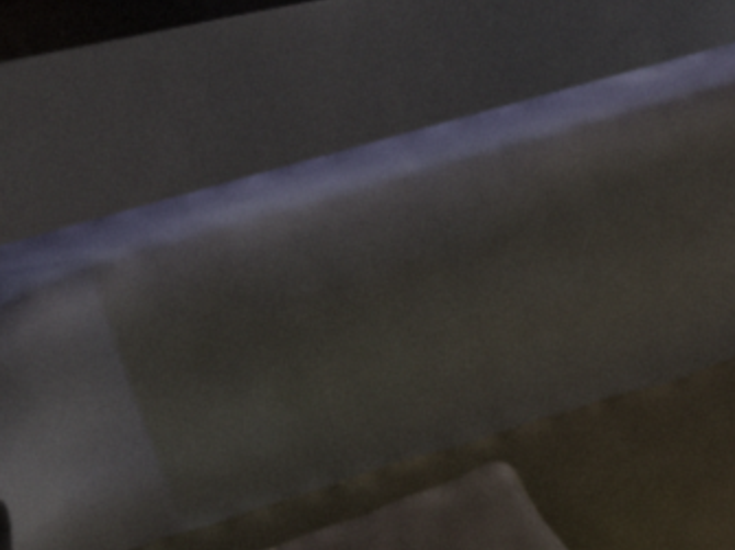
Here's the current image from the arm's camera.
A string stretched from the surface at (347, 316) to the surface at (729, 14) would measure 9 inches.
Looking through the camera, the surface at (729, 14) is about 18 inches away.
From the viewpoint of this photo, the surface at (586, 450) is 9 inches away.
